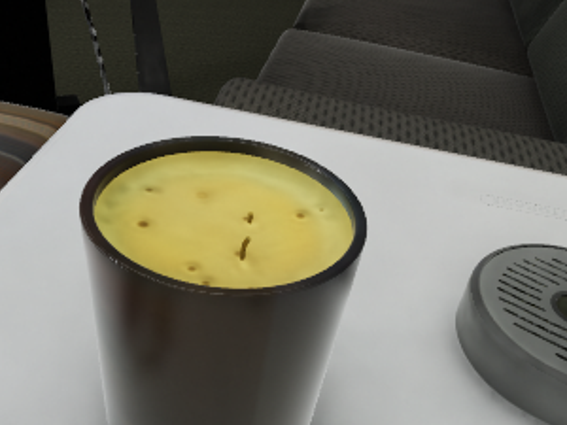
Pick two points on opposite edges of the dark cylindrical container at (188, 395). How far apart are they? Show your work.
Real span ≈ 7.8 cm
Edge pixels: (93, 312), (343, 312)
Span in the image = 343 − 93 = 250 px
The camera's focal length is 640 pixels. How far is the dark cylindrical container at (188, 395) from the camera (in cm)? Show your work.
Distance from the camera = focal length × real span / span in the image = 640 × 7.8 / 250 = 20.0 cm
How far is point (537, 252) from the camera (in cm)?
34.0
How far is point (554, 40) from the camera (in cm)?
117.0
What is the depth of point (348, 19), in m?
1.45
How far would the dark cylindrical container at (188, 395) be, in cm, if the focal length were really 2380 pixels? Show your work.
Distance from the camera = focal length × real span / span in the image = 2380 × 7.8 / 250 = 74.3 cm
